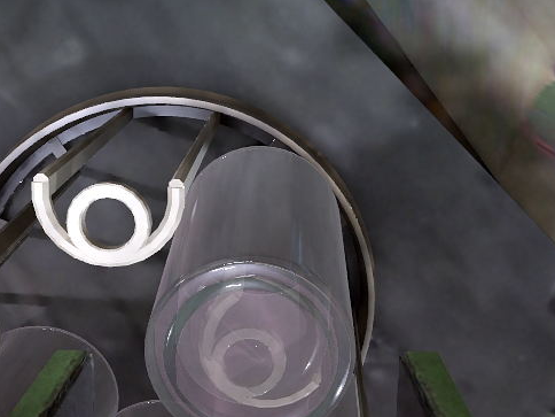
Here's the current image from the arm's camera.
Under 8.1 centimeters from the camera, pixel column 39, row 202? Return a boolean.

False

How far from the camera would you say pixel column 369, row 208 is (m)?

0.286 meters.

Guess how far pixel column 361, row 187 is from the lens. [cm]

28.4 centimeters.

